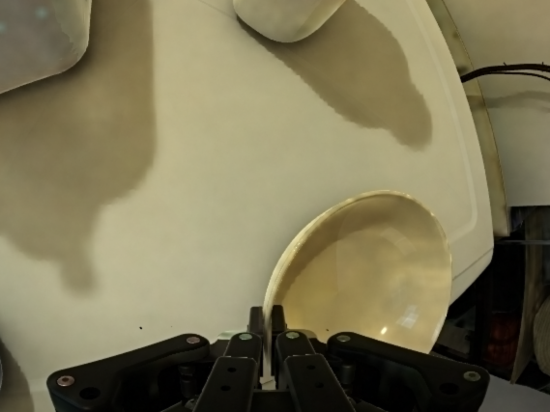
(1) Checking: how far is pixel [529, 342] from pixel [472, 227]?
[A] 59.9 inches
[B] 29.4 inches
Solution: B
(2) Checking: how far is pixel [44, 163] from pixel [401, 319]?
[A] 11.1 inches
[B] 6.6 inches
Solution: A
(3) Checking: how far is pixel [429, 280] from pixel [162, 225]?
[A] 7.6 inches
[B] 16.6 inches
Solution: A
(4) What's the distance from my viewpoint to pixel [401, 319]?
[A] 11.7 inches
[B] 17.8 inches
[C] 7.7 inches
[D] 5.1 inches
Solution: C
(5) Pixel [162, 225] is it farther from camera than pixel [275, 242]?
[A] No
[B] Yes
Solution: A
(6) How far from the camera would you say pixel [472, 227] is?
[A] 11.1 inches
[B] 6.8 inches
Solution: A
(7) Let me know the depth of pixel [44, 163].
[A] 5.6 inches
[B] 2.6 inches
[C] 0.6 inches
[D] 1.2 inches
Solution: A
(8) distance from camera to pixel [429, 280]?
[A] 3.8 inches
[B] 7.4 inches
[C] 14.4 inches
[D] 1.9 inches
Solution: B
